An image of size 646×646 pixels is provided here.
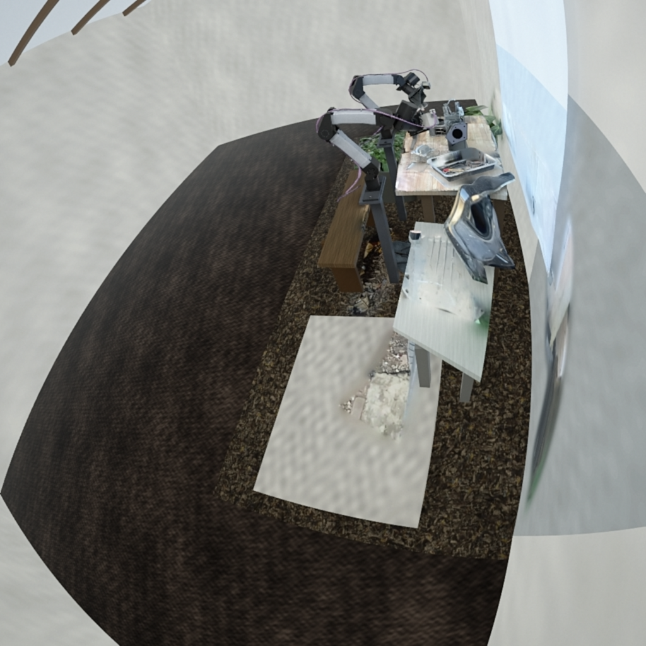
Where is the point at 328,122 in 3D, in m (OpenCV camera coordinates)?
(0.022, -0.807, 1.162)

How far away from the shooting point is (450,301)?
113.0 centimetres

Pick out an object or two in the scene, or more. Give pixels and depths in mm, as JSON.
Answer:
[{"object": "parts tray", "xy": [451, 157], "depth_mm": 1383}, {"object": "black vehicle panel", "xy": [481, 243], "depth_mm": 1144}]

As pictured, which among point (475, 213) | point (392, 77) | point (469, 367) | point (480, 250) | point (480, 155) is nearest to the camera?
point (469, 367)

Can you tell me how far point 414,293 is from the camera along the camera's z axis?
1210 millimetres

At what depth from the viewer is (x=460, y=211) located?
122.7cm

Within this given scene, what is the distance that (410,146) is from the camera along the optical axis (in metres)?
1.58

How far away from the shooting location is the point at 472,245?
1.14m

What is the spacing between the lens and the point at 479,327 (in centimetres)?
102.8

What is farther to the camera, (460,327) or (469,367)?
(460,327)

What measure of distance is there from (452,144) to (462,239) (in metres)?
0.58

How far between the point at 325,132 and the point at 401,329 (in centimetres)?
85.3

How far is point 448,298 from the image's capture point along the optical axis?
1.14 metres

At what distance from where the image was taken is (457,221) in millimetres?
1223

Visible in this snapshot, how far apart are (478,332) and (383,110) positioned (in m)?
0.92

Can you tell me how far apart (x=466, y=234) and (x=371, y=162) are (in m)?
0.51

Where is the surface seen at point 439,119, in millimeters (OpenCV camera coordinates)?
(667, -1167, 1563)

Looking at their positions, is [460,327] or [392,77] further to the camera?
[392,77]
